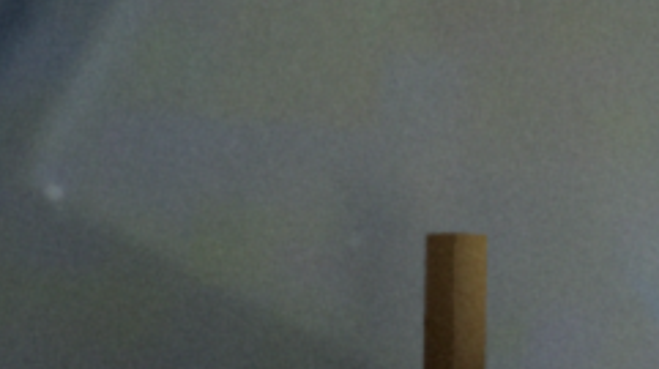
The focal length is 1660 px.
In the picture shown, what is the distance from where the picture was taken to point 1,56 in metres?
0.166

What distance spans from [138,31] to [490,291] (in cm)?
4.3

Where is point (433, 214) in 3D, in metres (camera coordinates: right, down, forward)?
(0.010, 0.003, 0.159)

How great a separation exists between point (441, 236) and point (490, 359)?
0.047m

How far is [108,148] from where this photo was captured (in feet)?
0.536

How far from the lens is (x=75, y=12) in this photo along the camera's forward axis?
0.165 metres

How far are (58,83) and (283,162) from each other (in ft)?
0.077

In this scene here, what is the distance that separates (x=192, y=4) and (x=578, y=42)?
0.124ft

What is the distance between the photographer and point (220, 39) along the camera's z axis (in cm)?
16.3

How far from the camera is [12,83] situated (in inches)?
6.51

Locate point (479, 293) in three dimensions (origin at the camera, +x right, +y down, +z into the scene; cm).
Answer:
(1.0, 0.7, 11.2)

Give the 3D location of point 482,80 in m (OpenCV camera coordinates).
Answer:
(0.015, -0.010, 0.160)

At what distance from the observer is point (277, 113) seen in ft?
0.530

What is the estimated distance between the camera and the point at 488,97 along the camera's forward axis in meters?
0.159

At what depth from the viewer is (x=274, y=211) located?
161 mm

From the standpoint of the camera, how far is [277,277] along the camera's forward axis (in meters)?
0.160

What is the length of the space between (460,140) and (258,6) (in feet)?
0.078
